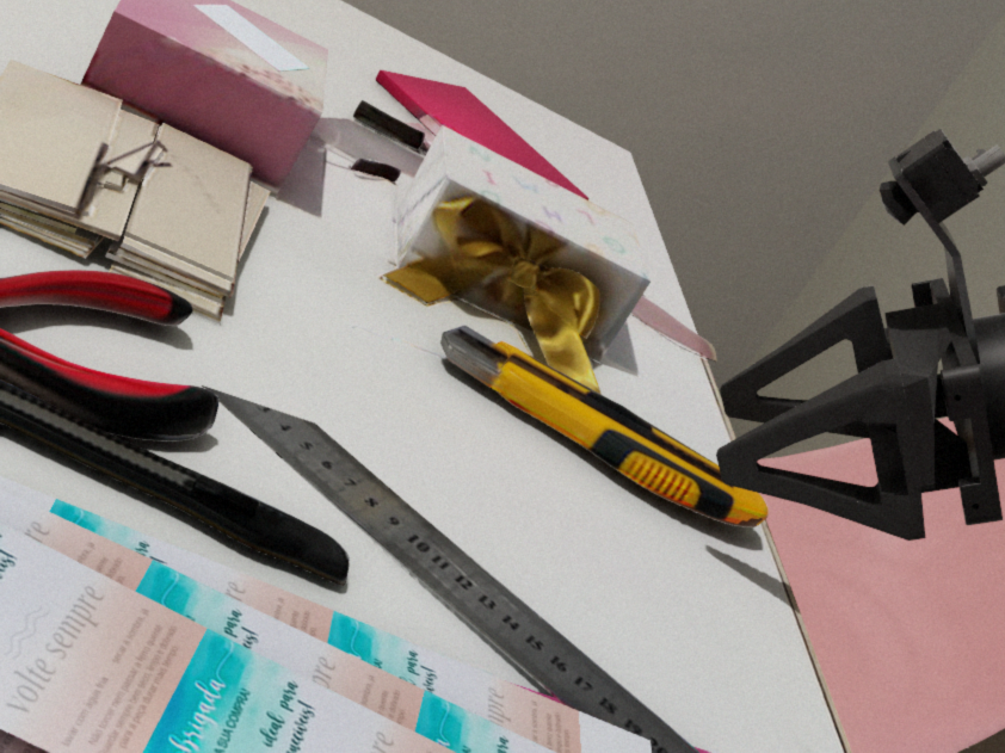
What is the longest measurement of the yellow utility knife near (695, 487), in centimetres?
15.2 cm
What distance is the black slim utility knife near (119, 456) from the camera at, in centimetres?
37.0 cm
